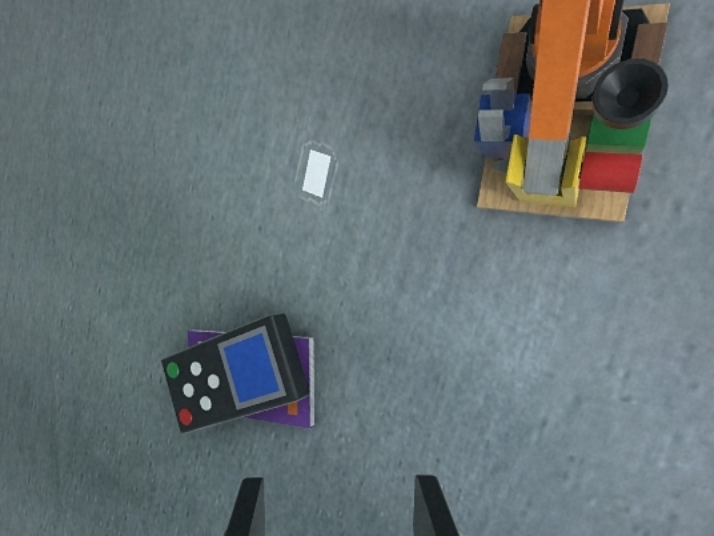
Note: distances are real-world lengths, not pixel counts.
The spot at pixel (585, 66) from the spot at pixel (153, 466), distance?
41.7 cm

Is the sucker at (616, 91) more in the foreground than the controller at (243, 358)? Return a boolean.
true

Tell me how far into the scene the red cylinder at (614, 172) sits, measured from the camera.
19.1 cm

